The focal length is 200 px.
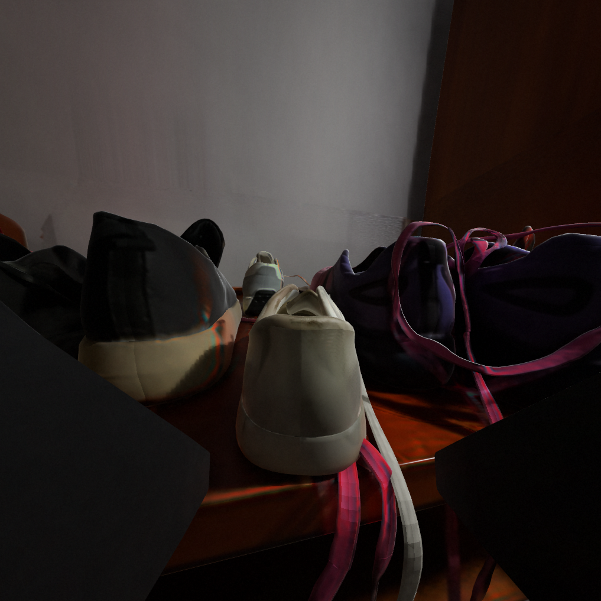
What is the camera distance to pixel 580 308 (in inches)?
4.58

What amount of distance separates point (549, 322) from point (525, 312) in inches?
0.43

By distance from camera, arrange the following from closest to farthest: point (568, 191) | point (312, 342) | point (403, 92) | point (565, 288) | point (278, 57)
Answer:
point (312, 342), point (565, 288), point (568, 191), point (278, 57), point (403, 92)

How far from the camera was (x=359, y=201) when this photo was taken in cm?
62.0

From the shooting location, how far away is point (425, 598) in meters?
0.143

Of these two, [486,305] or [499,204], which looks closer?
[486,305]

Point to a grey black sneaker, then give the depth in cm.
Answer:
(174,330), 12.4 cm

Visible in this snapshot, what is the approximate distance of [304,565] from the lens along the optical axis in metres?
0.157

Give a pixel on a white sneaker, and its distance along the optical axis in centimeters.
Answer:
(287,397), 7.4 centimeters

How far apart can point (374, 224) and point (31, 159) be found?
2.874 ft

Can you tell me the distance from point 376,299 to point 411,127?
74.4 centimetres

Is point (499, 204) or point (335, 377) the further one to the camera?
point (499, 204)

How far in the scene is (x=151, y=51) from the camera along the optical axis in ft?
1.507

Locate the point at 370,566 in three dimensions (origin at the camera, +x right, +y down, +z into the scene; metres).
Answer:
(0.055, 0.210, 0.157)

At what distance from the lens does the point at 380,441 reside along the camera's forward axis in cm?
10.1

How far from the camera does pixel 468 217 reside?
1.517 ft

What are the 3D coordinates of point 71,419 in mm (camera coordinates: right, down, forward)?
(-32, 16, 27)

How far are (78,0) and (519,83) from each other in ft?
2.965

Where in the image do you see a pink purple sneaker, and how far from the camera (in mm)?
(389, 296), 152 mm

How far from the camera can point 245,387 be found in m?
0.090
